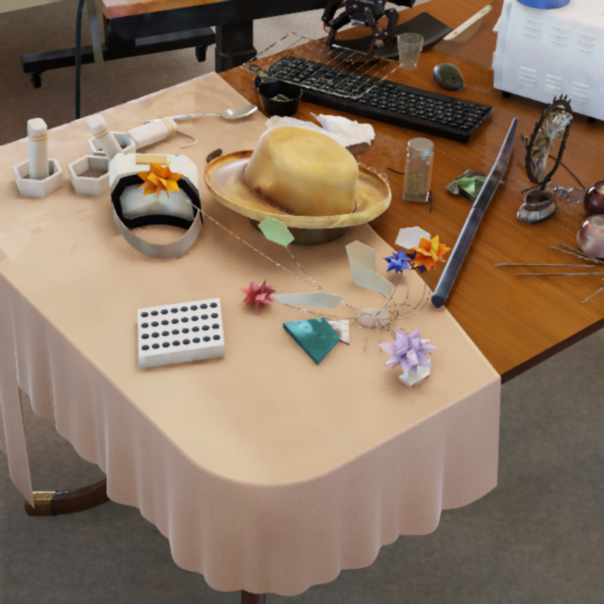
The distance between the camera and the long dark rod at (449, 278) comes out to 2.04 m.
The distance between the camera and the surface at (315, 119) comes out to 2.48 m.
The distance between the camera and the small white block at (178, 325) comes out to 1.94 m.
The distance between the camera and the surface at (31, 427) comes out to 2.92 m.
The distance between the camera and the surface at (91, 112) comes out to 4.05 m.
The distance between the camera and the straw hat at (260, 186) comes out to 2.13 m.
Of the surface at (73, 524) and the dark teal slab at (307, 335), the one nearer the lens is the dark teal slab at (307, 335).
